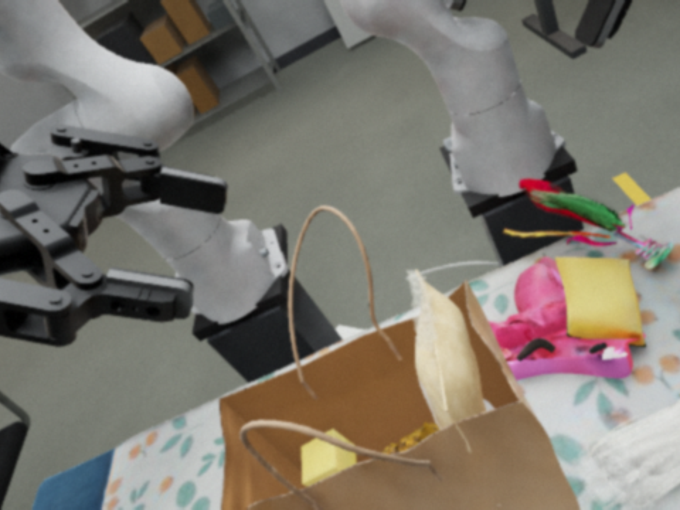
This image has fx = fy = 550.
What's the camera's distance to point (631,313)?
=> The distance from the camera to point (631,313) is 0.551 metres.
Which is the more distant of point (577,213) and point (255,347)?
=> Between point (577,213) and point (255,347), the object deeper in the scene is point (255,347).
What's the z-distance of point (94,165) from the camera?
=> The z-distance from the camera to point (94,165) is 0.310 metres.
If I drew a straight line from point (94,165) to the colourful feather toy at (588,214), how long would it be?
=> The distance separating point (94,165) and the colourful feather toy at (588,214) is roughly 0.525 metres.
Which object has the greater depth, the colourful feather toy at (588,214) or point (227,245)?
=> Depth comparison of the colourful feather toy at (588,214) and point (227,245): the farther is point (227,245).
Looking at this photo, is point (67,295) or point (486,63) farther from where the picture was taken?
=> Depth comparison of point (67,295) and point (486,63): the farther is point (486,63).
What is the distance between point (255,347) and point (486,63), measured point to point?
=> From point (255,347) to point (486,63) it is 0.588 metres.
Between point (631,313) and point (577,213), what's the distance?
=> A string stretched from point (631,313) to point (577,213) would measure 0.139 metres.
